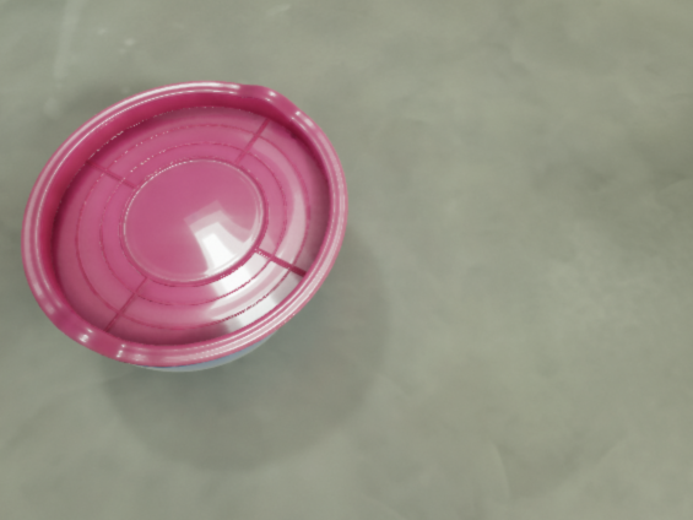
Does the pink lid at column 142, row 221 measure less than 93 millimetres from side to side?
No
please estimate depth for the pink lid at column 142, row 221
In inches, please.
14 inches
